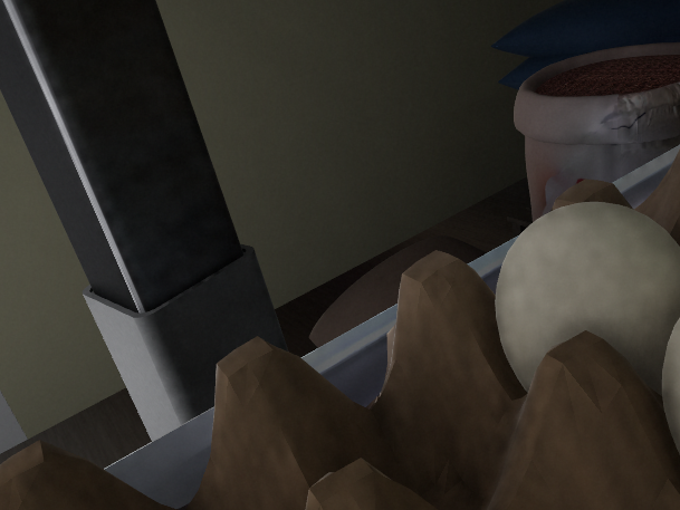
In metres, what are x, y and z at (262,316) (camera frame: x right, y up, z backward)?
(-0.079, -0.063, -0.682)

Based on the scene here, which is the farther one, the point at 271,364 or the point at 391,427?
the point at 391,427

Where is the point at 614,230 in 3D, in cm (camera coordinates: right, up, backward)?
(5.5, 0.5, -13.6)

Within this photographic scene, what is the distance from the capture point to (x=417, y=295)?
156 mm

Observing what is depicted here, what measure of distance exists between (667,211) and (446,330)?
9.3cm

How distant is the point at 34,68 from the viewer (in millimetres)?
513

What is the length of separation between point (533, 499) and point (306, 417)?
0.047 m

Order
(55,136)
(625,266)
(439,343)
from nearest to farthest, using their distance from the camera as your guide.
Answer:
(625,266) → (439,343) → (55,136)

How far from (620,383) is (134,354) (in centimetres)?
59.3

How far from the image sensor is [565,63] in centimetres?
158.9

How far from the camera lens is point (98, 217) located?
0.566 meters

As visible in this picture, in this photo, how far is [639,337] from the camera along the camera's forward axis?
132mm

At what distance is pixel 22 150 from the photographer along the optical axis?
185.9cm

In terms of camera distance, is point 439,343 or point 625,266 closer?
point 625,266

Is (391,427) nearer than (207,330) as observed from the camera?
Yes

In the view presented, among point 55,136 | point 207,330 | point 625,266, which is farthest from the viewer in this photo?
point 207,330

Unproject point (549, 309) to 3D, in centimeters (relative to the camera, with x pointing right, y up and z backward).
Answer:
(4.2, -1.1, -13.7)

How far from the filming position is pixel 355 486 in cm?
10.4

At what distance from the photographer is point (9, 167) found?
1.852 meters

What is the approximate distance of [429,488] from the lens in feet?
0.525

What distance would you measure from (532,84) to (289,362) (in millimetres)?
1489

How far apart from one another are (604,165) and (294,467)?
51.89 inches

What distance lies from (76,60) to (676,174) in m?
0.467
